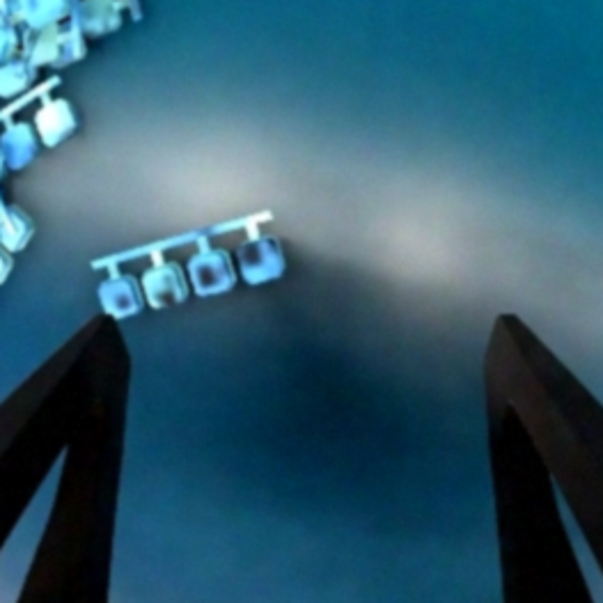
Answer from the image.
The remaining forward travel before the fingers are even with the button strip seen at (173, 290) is 1.4 inches.
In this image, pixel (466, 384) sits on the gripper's right.
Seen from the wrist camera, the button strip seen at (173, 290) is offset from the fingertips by 1.4 inches to the left.
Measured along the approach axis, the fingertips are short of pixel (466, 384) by 1.0 inches.
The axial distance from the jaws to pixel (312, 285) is 1.6 inches.
